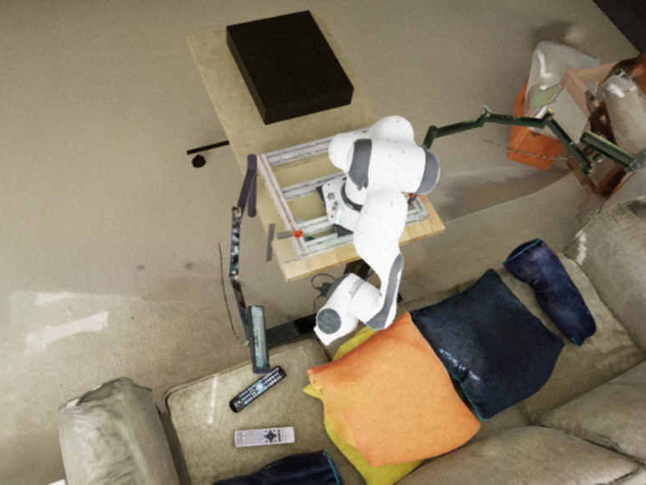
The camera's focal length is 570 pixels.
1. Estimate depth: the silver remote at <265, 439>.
Maybe 1.81 metres.
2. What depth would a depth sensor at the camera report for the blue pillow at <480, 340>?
1.92 metres.
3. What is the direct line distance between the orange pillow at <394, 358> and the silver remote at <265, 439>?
0.49 metres or so.
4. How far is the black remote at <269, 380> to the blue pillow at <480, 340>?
Somewhere around 0.72 metres.
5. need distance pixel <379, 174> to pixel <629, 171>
roughly 1.73 metres
